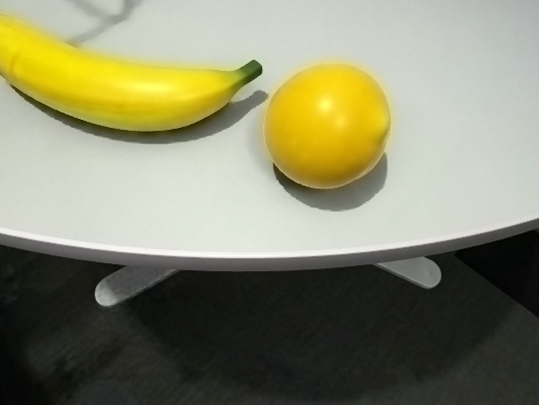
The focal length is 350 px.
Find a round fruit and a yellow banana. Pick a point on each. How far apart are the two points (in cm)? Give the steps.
Round fruit: pixel (346, 141), depth: about 14.0 cm
Yellow banana: pixel (134, 89), depth: about 17.1 cm
Difference in the image plane: about 10.2 cm
Depth difference = 17.1 - 14.0 = 3.1 cm
Straight-line distance = sqrt(difference in the image plane^2 + depth difference^2) = sqrt(10.2^2 + 3.1^2) = 10.7 cm
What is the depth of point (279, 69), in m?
0.236
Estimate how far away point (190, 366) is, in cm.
78.4
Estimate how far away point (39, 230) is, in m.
0.157
